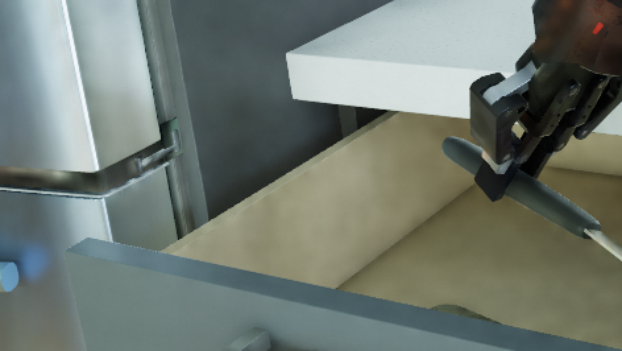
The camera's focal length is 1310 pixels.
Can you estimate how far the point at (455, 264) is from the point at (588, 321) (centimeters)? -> approximately 15.0 cm
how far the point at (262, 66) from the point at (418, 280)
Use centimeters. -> approximately 21.4 cm
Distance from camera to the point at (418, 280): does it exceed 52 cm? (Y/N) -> Y
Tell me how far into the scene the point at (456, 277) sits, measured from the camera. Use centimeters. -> approximately 105.8 cm
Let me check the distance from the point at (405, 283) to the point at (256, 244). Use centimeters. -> approximately 14.6 cm
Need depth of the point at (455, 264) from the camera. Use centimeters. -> approximately 108.0 cm
